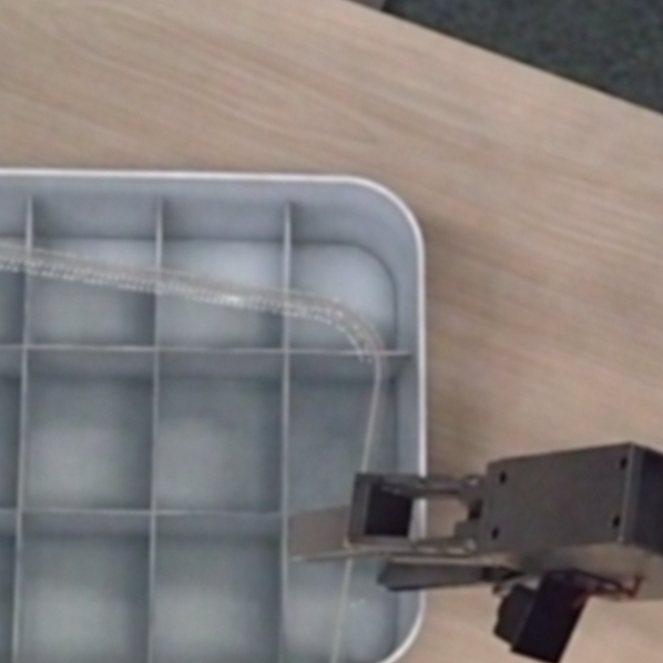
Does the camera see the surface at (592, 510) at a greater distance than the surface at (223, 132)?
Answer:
No
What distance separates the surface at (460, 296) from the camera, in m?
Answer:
~1.33m
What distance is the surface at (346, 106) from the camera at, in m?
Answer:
~1.35m
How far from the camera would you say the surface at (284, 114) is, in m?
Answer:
~1.35m
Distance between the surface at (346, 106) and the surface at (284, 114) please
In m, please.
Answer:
~0.03m
